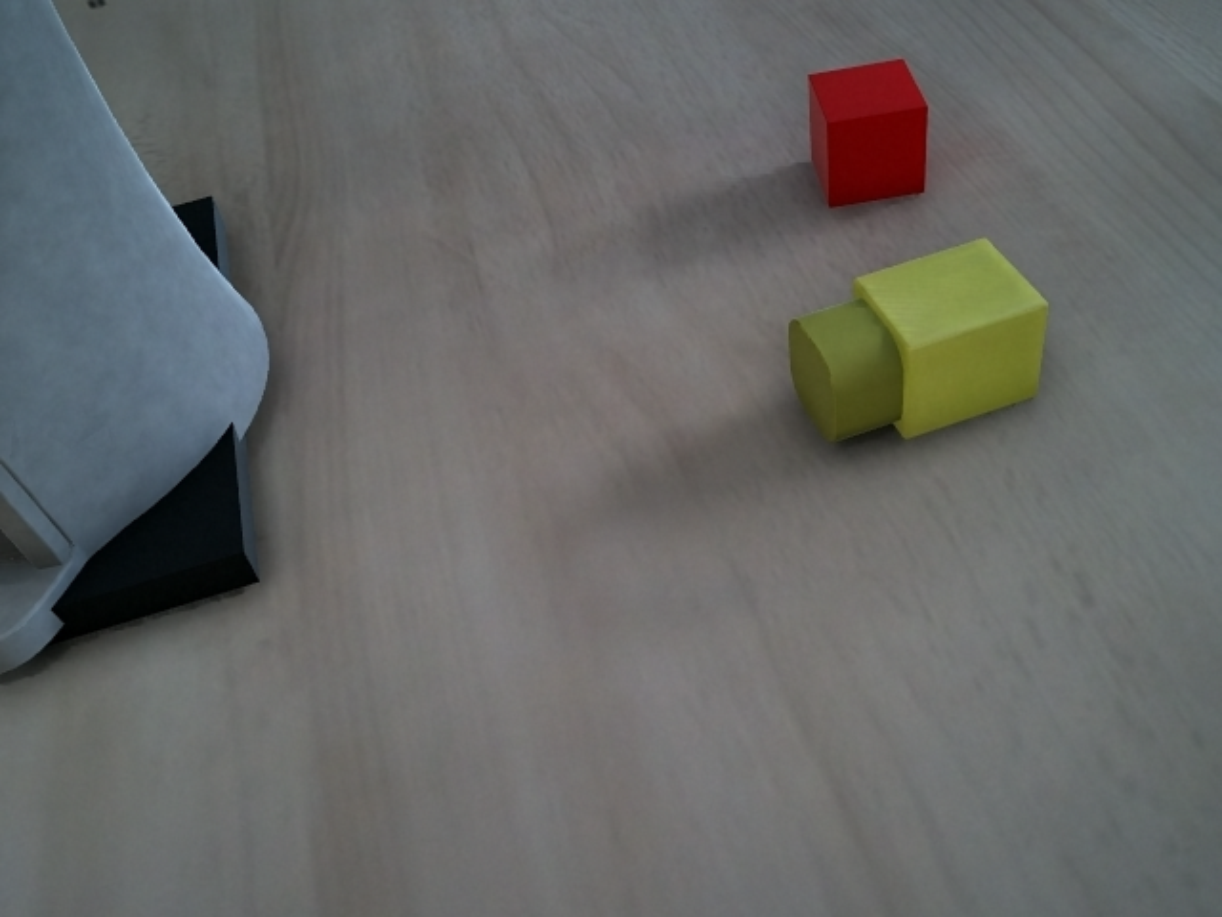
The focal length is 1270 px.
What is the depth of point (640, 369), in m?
0.355
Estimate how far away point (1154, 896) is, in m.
0.231
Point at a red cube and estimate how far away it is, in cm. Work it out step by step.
Position in the image: (873, 109)
Edges: (858, 67), (880, 198)
Size in pixels = √((880 − 858)² + (198 − 67)²) = 133 px
True size ≈ 4.1 cm
Distance from the camera = focal length × true size ÷ size in pixels = 1270 × 4.1 ÷ 133 = 39.2 cm
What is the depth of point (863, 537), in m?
0.301
